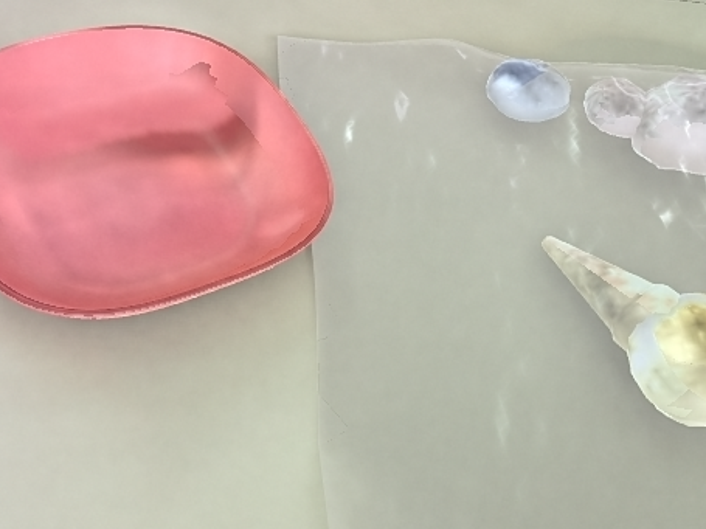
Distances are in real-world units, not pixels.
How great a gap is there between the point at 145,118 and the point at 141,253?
0.076 metres

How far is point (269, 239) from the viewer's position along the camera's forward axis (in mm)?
287

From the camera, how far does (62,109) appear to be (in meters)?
0.303

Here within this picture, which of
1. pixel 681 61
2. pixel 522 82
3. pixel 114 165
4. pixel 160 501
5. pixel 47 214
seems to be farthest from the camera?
pixel 681 61

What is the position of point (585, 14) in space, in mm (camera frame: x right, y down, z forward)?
(153, -164, 464)

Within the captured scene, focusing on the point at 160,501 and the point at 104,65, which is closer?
the point at 160,501

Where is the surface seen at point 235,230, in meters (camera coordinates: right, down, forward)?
(-0.051, -0.014, 0.293)

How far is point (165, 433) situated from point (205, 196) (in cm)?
10.9

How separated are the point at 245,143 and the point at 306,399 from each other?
0.125m

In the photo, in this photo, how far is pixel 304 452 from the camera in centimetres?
24.7

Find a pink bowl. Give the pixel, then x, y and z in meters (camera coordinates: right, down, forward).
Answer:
(123, 172), at (-0.100, -0.039, 0.299)

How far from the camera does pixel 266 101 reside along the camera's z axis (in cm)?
31.2

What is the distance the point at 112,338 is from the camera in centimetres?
25.6

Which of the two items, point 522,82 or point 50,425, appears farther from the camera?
point 522,82

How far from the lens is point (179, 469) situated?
23.3 cm

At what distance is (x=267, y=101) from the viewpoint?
311 mm

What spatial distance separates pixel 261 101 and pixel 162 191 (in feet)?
0.200

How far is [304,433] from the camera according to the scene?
9.88 inches
